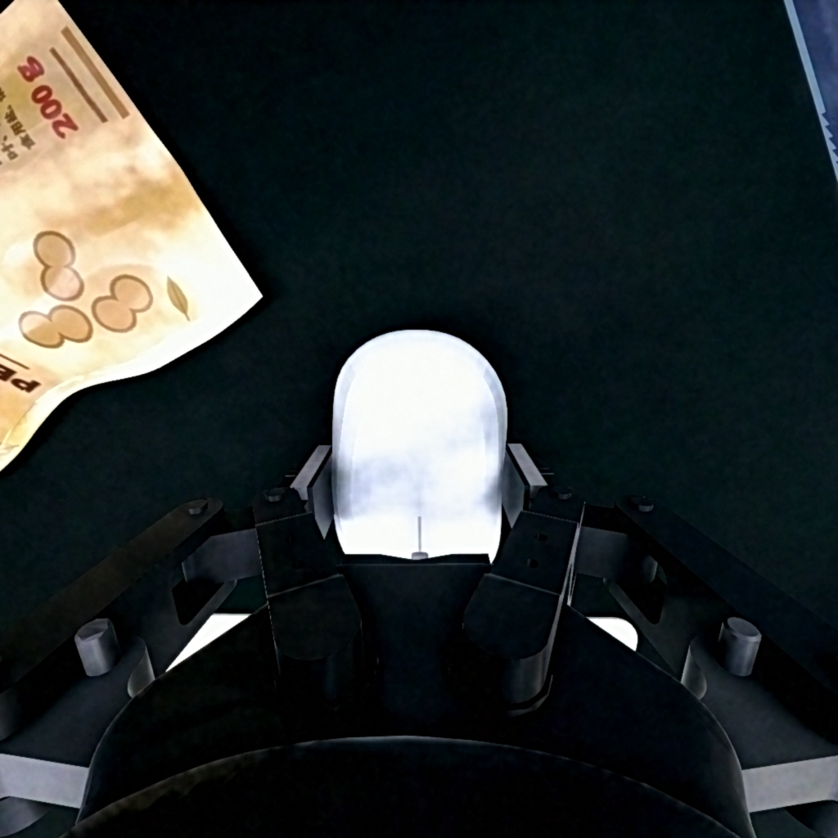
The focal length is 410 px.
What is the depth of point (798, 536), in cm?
18.2
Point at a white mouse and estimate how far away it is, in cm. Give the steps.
Position in the image: (433, 458)
Edges: (332, 441), (505, 448)
Size in pixels = √((505 - 332)² + (448 - 441)²) = 173 px
Real size ≈ 5.6 cm
Distance from the camera = focal length · real size / size in pixels = 410 · 5.6 / 173 = 13.3 cm
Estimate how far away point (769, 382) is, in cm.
16.1
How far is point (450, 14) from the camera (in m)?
0.127
